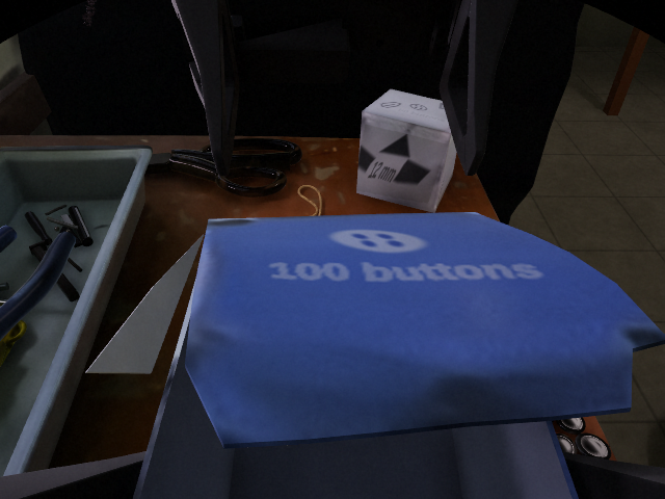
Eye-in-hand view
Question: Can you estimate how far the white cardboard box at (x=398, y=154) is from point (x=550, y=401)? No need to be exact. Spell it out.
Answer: fourteen inches

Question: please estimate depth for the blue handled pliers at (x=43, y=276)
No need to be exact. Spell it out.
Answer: thirteen inches

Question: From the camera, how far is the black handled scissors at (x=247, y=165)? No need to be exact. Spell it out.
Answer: nineteen inches

